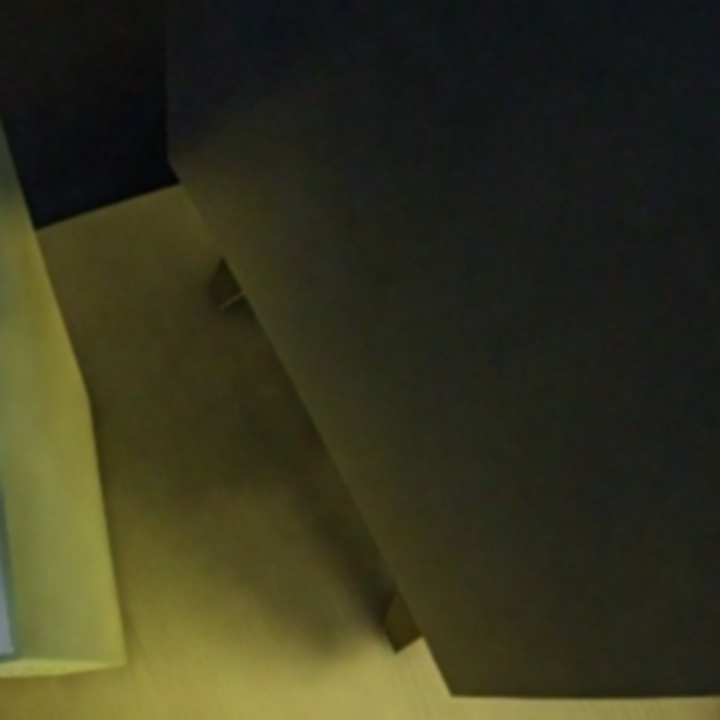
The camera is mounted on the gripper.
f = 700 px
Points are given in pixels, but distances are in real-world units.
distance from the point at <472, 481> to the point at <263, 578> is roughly nine inches
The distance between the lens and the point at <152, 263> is nineteen inches.
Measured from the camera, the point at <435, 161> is seven inches away.
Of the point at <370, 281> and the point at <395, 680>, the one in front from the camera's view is the point at <370, 281>.
